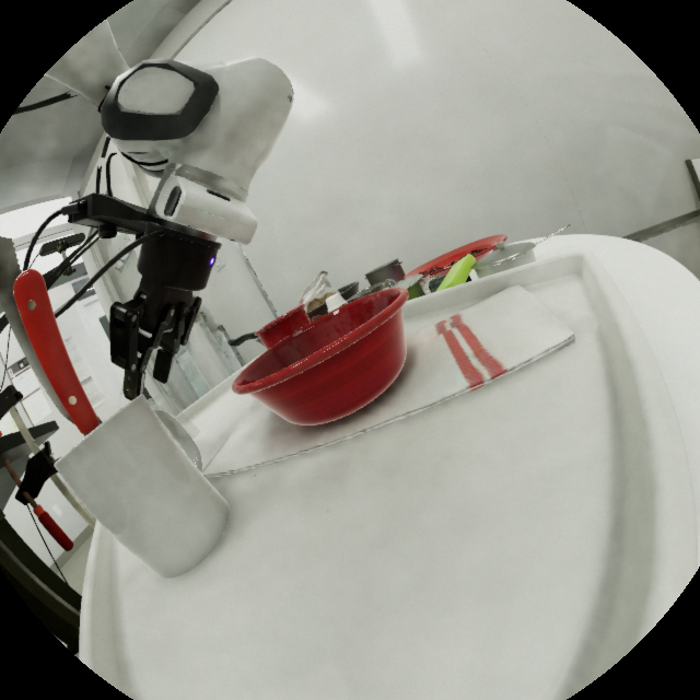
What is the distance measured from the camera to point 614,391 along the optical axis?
0.09 metres

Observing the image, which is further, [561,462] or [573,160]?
[573,160]

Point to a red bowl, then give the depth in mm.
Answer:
(326, 357), 156 mm

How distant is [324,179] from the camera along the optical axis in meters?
0.86

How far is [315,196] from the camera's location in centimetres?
89.6

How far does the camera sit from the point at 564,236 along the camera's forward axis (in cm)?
37.0

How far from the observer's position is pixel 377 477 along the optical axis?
134mm

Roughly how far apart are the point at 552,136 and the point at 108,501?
1163 mm

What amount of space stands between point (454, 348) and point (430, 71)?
98.4 centimetres

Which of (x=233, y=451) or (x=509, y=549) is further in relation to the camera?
(x=233, y=451)

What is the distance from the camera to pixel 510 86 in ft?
1.69

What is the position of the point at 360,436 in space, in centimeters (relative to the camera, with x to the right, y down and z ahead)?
(0.7, 5.6, 17.7)

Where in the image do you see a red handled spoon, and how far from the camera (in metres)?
(65, 378), 0.085 metres

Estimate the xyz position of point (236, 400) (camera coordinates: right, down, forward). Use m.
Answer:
(-0.189, 0.085, 0.442)

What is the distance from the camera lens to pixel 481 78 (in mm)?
532

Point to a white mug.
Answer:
(158,520)

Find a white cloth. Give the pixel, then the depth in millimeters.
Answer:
[307,290], 712 millimeters

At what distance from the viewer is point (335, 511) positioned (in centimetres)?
12.4

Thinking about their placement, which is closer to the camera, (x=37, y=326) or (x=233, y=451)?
(x=37, y=326)

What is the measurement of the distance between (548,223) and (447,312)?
730mm

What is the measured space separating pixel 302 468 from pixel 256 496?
1.49 inches
